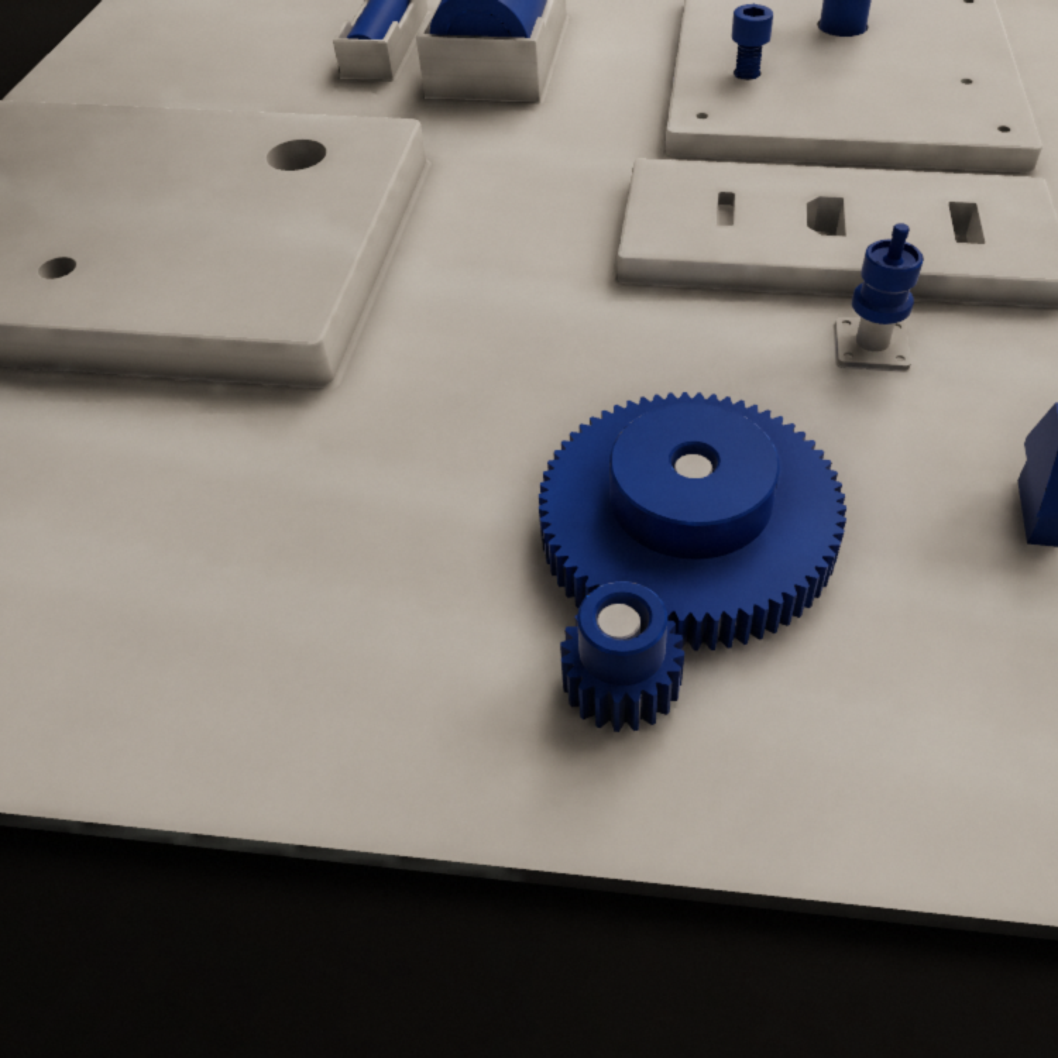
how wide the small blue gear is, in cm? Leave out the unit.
2.2
